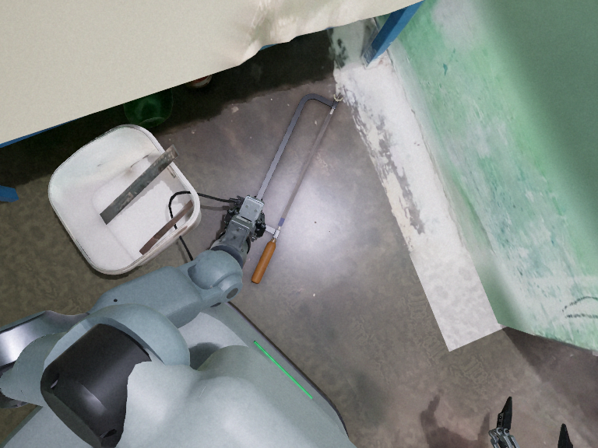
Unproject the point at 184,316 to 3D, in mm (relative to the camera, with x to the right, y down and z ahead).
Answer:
(-198, 159, 909)

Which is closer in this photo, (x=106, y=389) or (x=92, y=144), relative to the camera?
(x=106, y=389)

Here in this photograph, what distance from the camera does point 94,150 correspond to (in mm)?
1042

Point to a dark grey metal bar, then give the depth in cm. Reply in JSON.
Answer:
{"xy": [113, 208], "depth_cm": 118.5}

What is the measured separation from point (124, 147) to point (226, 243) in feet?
1.033

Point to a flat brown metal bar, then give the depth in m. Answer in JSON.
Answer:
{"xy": [156, 236], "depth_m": 1.167}

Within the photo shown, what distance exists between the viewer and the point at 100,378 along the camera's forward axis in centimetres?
45.6

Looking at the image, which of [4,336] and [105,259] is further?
[105,259]

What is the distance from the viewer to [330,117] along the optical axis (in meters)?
1.273

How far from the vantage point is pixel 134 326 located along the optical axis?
49.0 cm

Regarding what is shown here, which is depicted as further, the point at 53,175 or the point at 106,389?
the point at 53,175

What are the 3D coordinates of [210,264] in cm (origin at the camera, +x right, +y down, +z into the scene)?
(-16.2, 7.3, 96.5)

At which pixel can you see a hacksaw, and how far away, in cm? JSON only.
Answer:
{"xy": [263, 264], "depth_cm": 123.0}

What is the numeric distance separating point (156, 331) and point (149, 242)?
73.2 cm

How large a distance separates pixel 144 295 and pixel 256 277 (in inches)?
15.13

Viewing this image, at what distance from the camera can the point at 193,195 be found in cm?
102.2

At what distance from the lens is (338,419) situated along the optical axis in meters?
1.089

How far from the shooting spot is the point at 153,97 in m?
1.148

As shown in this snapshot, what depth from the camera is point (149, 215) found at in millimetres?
1239

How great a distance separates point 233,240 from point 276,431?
588 millimetres
